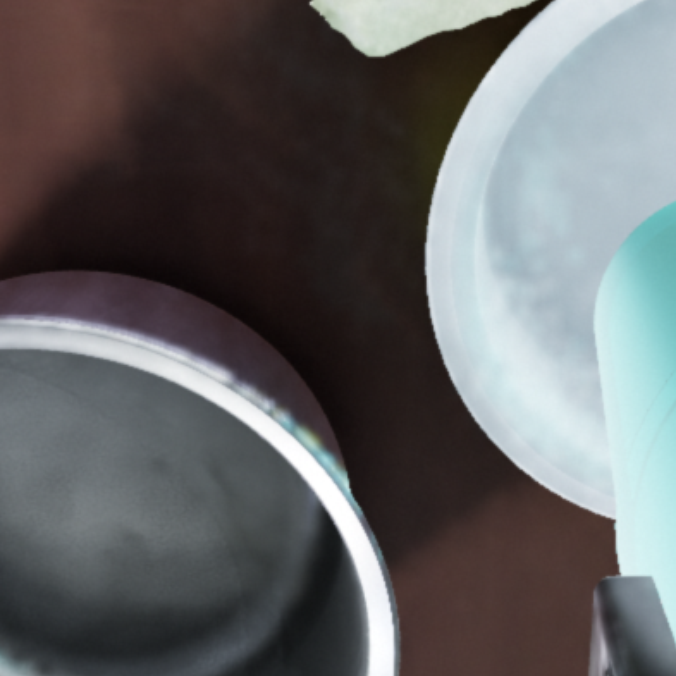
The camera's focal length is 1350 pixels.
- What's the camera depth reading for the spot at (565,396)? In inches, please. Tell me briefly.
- About 12.8 inches.
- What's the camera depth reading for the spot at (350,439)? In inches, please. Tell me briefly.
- About 14.4 inches.
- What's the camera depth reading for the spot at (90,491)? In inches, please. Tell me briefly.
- About 14.4 inches.
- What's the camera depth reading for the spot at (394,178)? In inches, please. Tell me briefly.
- About 13.4 inches.
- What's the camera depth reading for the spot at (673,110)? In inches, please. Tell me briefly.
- About 13.0 inches.
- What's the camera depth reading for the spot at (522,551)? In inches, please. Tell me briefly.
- About 14.8 inches.
